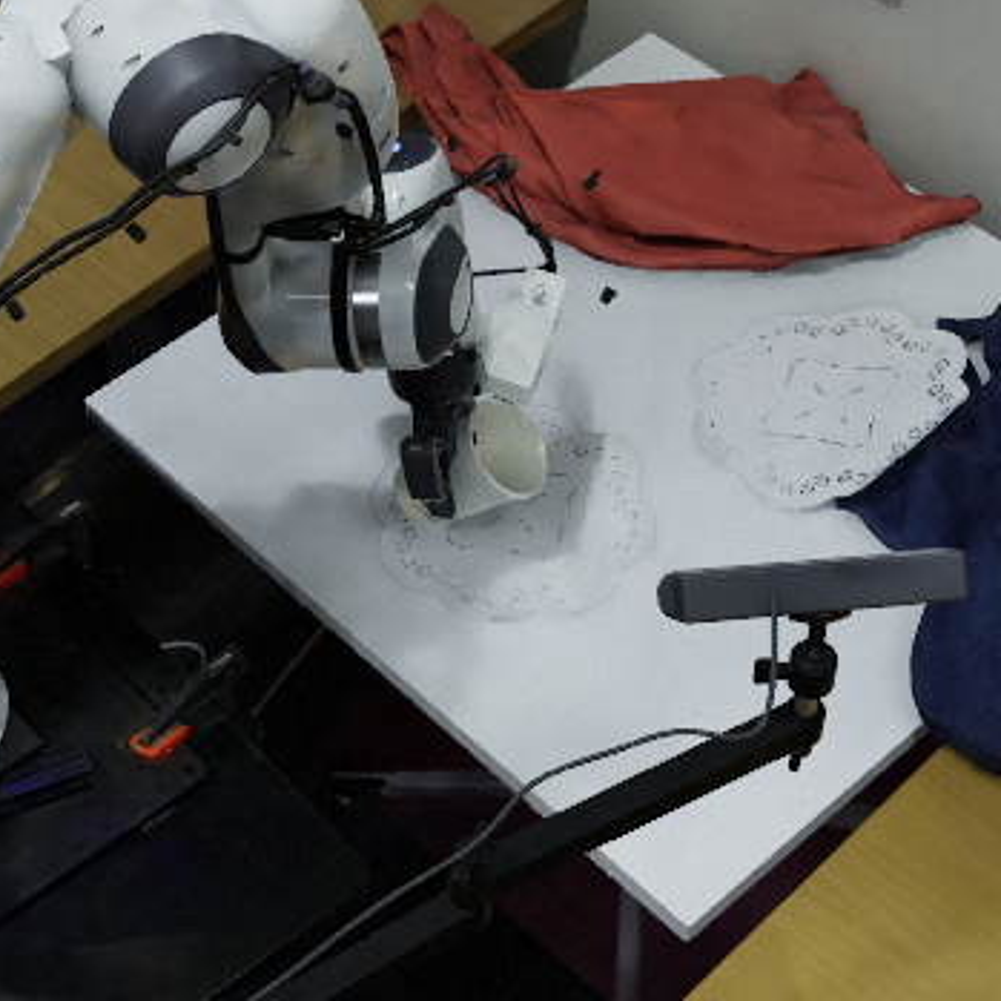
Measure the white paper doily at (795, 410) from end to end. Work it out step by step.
Real span ~ 23.2 cm
Opposite edges: (694, 418), (963, 399)
Span in pixels = sqrt((963 - 694)**2 + (418 - 399)**2) = 270 px
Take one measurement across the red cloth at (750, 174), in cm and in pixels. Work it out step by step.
Real span ~ 54.4 cm
Opposite edges: (418, 114), (969, 214)
Span in pixels = sqrt((969 - 418)**2 + (214 - 114)**2) = 560 px
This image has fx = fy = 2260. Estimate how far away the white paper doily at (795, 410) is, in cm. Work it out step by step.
Depth = focal length * real span / span in pixels = 2260 * 23.2 / 270 = 194.2 cm
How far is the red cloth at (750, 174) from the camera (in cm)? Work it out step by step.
Depth = focal length * real span / span in pixels = 2260 * 54.4 / 560 = 219.5 cm
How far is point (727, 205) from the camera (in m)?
2.155
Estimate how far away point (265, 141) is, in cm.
130.5
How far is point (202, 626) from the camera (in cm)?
283.3
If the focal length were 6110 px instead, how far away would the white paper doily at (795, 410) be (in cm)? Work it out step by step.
Depth = focal length * real span / span in pixels = 6110 * 23.2 / 270 = 525.0 cm
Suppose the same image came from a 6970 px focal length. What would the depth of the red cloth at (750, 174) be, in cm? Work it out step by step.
Depth = focal length * real span / span in pixels = 6970 * 54.4 / 560 = 677.1 cm
